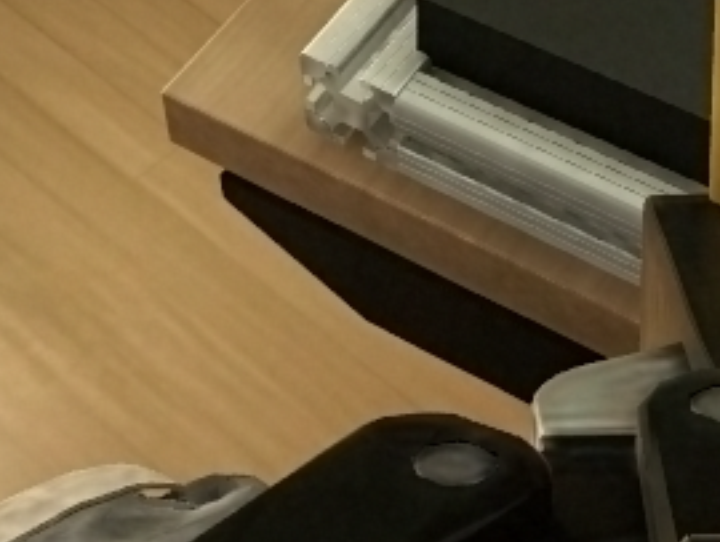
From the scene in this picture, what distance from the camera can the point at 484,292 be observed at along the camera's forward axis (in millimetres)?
646

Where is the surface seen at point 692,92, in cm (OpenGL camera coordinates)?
(9.8, 5.3, -58.0)

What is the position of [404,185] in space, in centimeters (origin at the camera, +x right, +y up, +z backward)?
(1.4, 2.8, -64.5)

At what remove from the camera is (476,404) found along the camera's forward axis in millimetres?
1475

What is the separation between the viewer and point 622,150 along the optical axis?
2.004 ft

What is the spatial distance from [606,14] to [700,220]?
17.72 inches

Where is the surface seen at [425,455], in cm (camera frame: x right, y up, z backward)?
(0.4, -1.1, -12.1)

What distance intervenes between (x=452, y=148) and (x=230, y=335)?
3.001 ft

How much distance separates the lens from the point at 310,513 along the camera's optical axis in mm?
116

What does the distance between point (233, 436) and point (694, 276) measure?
4.342ft

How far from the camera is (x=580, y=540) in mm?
122

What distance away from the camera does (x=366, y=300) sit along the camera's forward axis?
2.259 feet

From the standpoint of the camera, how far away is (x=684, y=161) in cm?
59.1

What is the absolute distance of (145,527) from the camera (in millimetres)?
961

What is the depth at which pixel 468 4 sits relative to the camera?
0.606 metres
